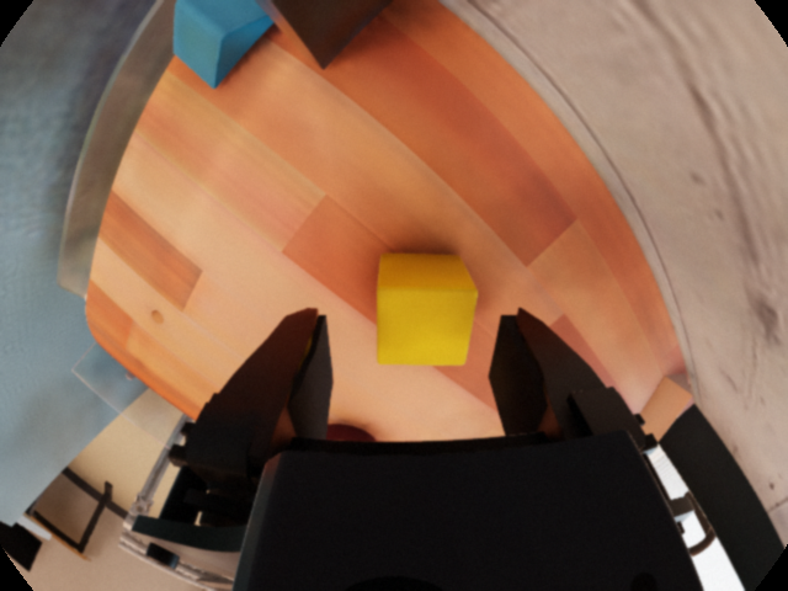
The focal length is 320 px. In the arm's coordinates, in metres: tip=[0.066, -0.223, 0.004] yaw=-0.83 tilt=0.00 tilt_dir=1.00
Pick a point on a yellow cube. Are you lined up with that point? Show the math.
Yellow cube: pixel (435, 298)
Spot straight below the gripper: (411, 326)
Gap right in the picture: about 0.007 m
Gap up in the picture: about 0.010 m
Picture right, in the arm's axes = (cos(yaw), sin(yaw)) = (cos(-0.83), sin(-0.83)) = (0.675, -0.738)
Picture up, in the arm's axes = (-sin(yaw), cos(yaw)) = (0.738, 0.675)
Move = gap right * picture right + gap up * picture up = 0.007 * (0.675, -0.738) + 0.010 * (0.738, 0.675) = (0.012, 0.002) m
New position = tip + move = (0.066, -0.223) + (0.012, 0.002) = (0.078, -0.221) m
Length of the move = sqrt(0.012^2 + 0.002^2) = 0.012 m
Lined up (within 0.02 m)? 0.012 < 0.02, so yes
